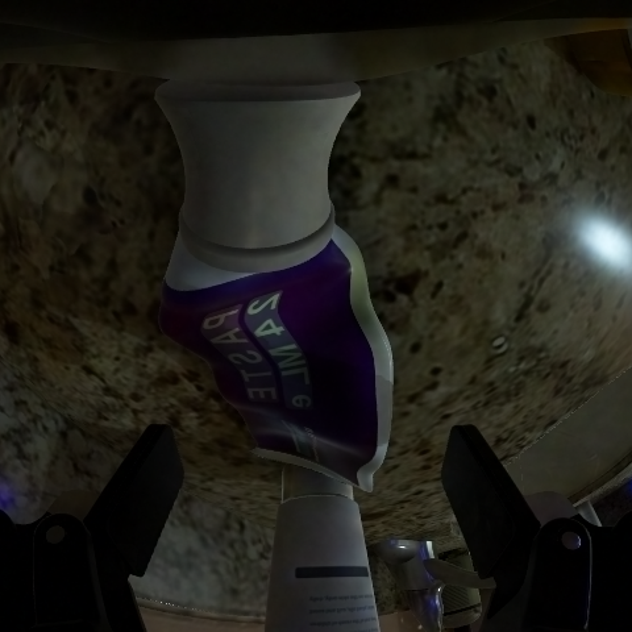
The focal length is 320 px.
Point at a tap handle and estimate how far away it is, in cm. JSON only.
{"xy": [419, 606], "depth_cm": 22.6}
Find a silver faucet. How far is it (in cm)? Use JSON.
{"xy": [418, 570], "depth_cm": 25.6}
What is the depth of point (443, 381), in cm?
11.3
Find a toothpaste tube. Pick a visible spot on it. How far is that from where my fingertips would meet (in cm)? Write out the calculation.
Where the fingertips would meet: pixel (312, 437), depth ≈ 8.8 cm
Toothpaste tube: pixel (270, 331), depth ≈ 7.4 cm
Forward = object depth - fingertip depth = 7.4 - 8.8 = -1.4 cm
Right of the fingertips ≈ -1.0 cm
Down from the fingertips ≈ -3.2 cm
Total distance = sqrt(forward^2 + right^2 + down^2) = sqrt((-1.4)^2 + (-1.0)^2 + (-3.2)^2) = 3.6 cm
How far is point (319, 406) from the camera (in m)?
0.085
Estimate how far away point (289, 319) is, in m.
0.074
